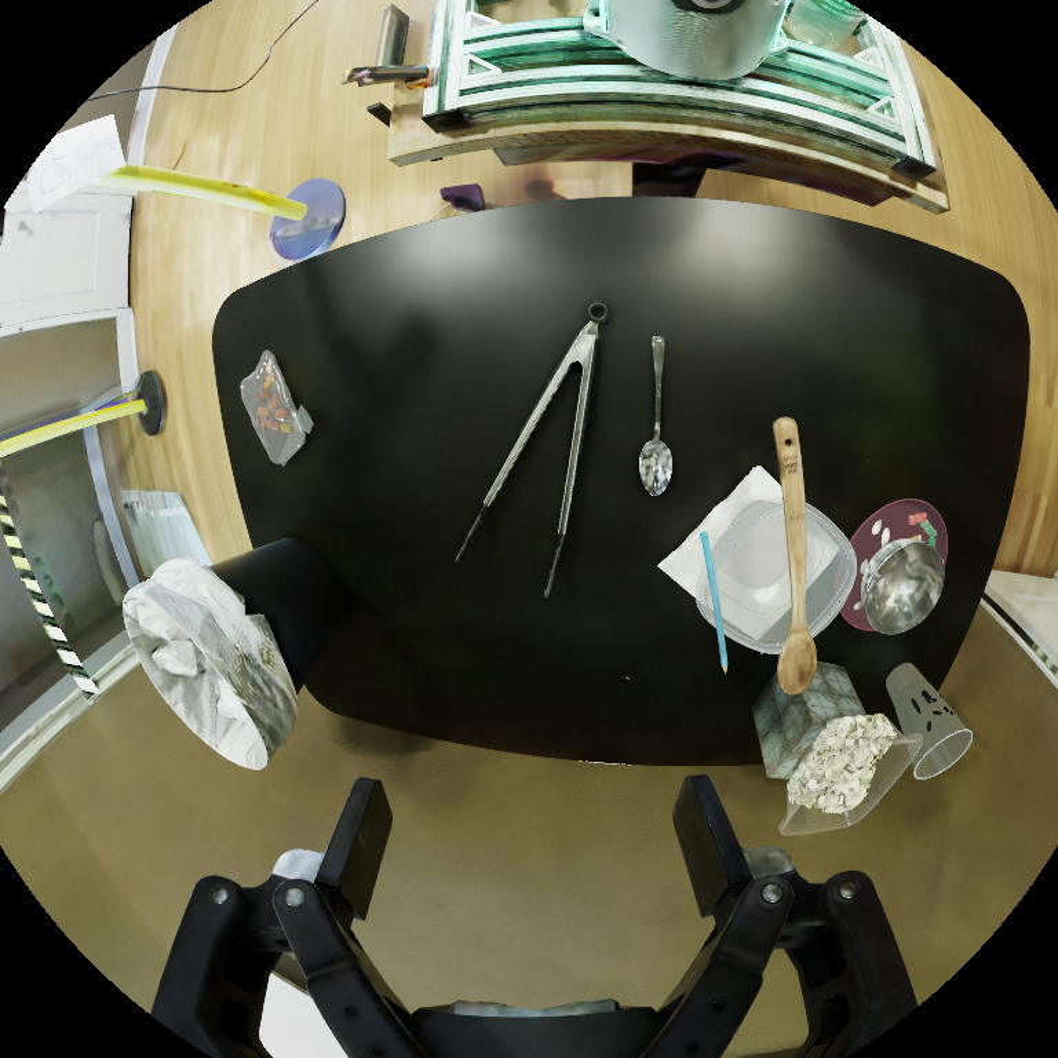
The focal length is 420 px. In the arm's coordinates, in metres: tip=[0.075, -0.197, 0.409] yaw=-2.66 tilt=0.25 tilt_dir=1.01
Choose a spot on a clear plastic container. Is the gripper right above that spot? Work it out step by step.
Clear plastic container: pixel (850, 733)
Spot straight below the gripper: (604, 463)
Gap right in the picture: about 0.307 m
Gap up in the picture: about -0.220 m
Picture right, in the arm's axes = (cos(yaw), sin(yaw)) = (cos(-2.66), sin(-2.66)) = (-0.886, -0.463)
Picture up, in the arm's axes = (-sin(yaw), cos(yaw)) = (0.463, -0.886)
Move = gap right * picture right + gap up * picture up = 0.307 * (-0.886, -0.463) + (-0.220) * (0.463, -0.886) = (-0.374, 0.053) m
New position = tip + move = (0.075, -0.197) + (-0.374, 0.053) = (-0.299, -0.144) m
Distance to move = sqrt((-0.374)^2 + 0.053^2) = 0.378 m
Lined up (within 0.02 m)? 0.378 >= 0.02, so no
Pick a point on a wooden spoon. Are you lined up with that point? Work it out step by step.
Wooden spoon: pixel (792, 488)
Spot straight below the gripper: (604, 463)
Gap right in the picture: about 0.173 m
Gap up in the picture: about 0.019 m, ignoring height (the point only appears below the landing spot because of the viewpoint)
Picture right, in the arm's axes = (cos(yaw), sin(yaw)) = (cos(-2.66), sin(-2.66)) = (-0.886, -0.463)
Picture up, in the arm's axes = (-sin(yaw), cos(yaw)) = (0.463, -0.886)
Move = gap right * picture right + gap up * picture up = 0.173 * (-0.886, -0.463) + 0.019 * (0.463, -0.886) = (-0.144, -0.097) m
New position = tip + move = (0.075, -0.197) + (-0.144, -0.097) = (-0.069, -0.294) m
Distance to move = sqrt((-0.144)^2 + (-0.097)^2) = 0.174 m
Lined up (within 0.02 m)? 0.174 >= 0.02, so no
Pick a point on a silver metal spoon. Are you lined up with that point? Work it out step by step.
Silver metal spoon: pixel (656, 462)
Spot straight below the gripper: (604, 463)
Gap right in the picture: about 0.056 m
Gap up in the picture: about 0.007 m
Picture right, in the arm's axes = (cos(yaw), sin(yaw)) = (cos(-2.66), sin(-2.66)) = (-0.886, -0.463)
Picture up, in the arm's axes = (-sin(yaw), cos(yaw)) = (0.463, -0.886)
Move = gap right * picture right + gap up * picture up = 0.056 * (-0.886, -0.463) + 0.007 * (0.463, -0.886) = (-0.046, -0.032) m
New position = tip + move = (0.075, -0.197) + (-0.046, -0.032) = (0.029, -0.229) m
Distance to move = sqrt((-0.046)^2 + (-0.032)^2) = 0.056 m
Lined up (within 0.02 m)? 0.056 >= 0.02, so no
